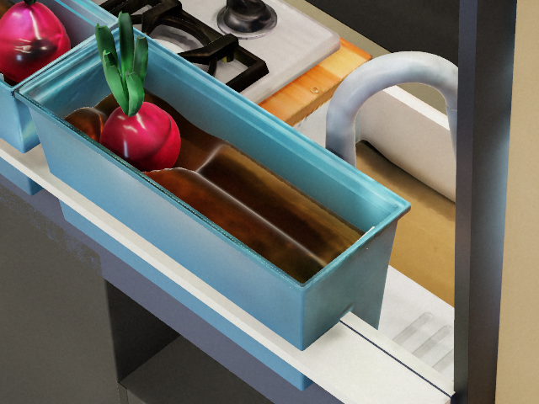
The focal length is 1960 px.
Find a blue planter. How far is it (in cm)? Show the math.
Location: (232, 225)
Opposite edges: (167, 254), (262, 107)
Apparent span = √((262 - 167)² + (254 - 107)²) = 175 px
True span ≈ 11.4 cm
Distance = focal length × true span / apparent span = 1960 × 11.4 / 175 = 127.7 cm
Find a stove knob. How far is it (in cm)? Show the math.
Location: (258, 18)
Opposite edges: (223, 15), (270, 15)
Apparent span = 270 - 223 = 47 px
True span ≈ 3.8 cm
Distance = focal length × true span / apparent span = 1960 × 3.8 / 47 = 158.5 cm
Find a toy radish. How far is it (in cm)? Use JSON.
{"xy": [139, 121], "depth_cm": 127.4}
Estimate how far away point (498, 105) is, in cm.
103.8
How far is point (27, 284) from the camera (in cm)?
156.6
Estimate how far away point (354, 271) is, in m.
1.217
